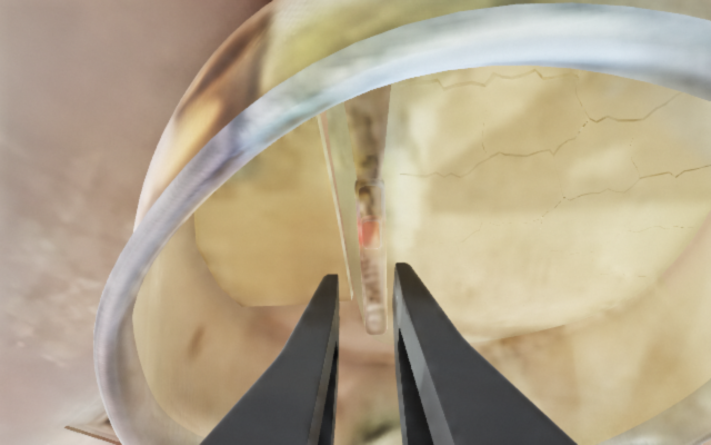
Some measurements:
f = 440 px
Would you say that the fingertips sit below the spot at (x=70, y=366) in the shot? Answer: No
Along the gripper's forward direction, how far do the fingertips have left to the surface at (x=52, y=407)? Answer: About 0.044 metres
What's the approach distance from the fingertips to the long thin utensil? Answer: About 0.023 metres
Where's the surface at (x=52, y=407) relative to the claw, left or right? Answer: Left
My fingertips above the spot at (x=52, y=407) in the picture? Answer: Yes
